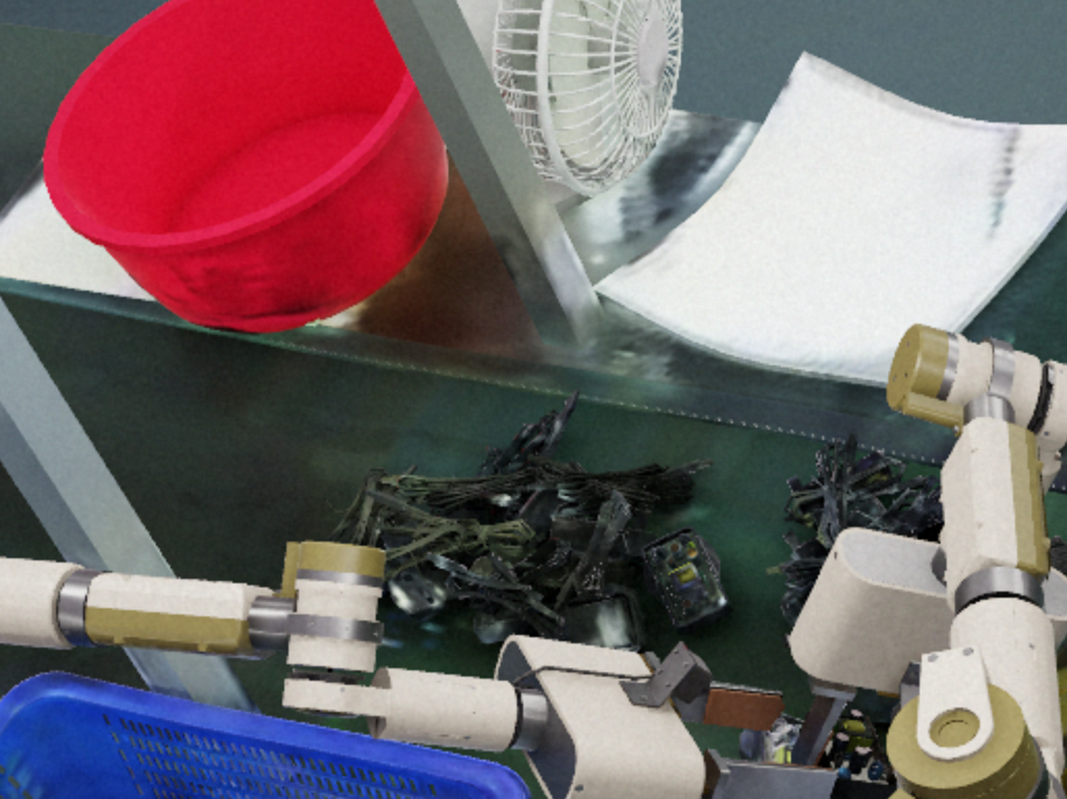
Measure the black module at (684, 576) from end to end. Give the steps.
True size ≈ 7.8 cm
Endpoints: (665, 535), (707, 626)
Apparent size = √((707 − 665)² + (626 − 535)²) = 100 px
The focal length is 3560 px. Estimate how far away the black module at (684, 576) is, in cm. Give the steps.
Distance from the camera = focal length × true size / apparent size = 3560 × 7.8 / 100 = 277.7 cm
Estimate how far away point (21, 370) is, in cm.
238.8
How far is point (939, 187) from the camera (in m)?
2.851
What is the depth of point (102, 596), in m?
2.147
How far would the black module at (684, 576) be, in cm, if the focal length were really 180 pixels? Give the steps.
Distance from the camera = focal length × true size / apparent size = 180 × 7.8 / 100 = 14.0 cm
